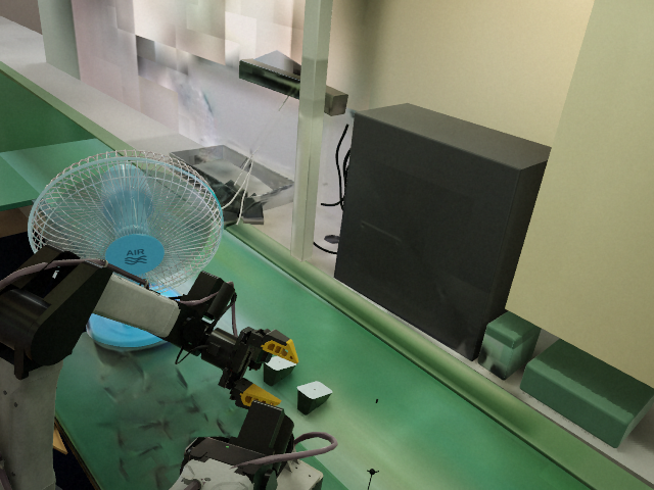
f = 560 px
In three-dimensional space, how far apart are the dock at (x=306, y=402) and the blue desk fan at (x=158, y=245)? Answer: about 391 millimeters
In three-dimensional space, how far apart are the point at (x=532, y=369) and the point at (x=307, y=362)? Answer: about 450 millimeters
In three-dimensional space, how far apart are the point at (x=468, y=436) and the point at (x=196, y=156)? Answer: about 1457 millimeters
In three-dimensional space, how far apart are the point at (x=435, y=178) and the point at (x=315, y=110)? Answer: about 363 millimeters
Depth reading at the blue desk fan at (x=158, y=245)? Answer: about 979 millimeters
how far away is the point at (x=435, y=178) from the camera in this shot Answer: about 1144 millimeters
Which one is less deep in the scene, the point at (x=532, y=369) or the point at (x=315, y=110)? Answer: the point at (x=532, y=369)
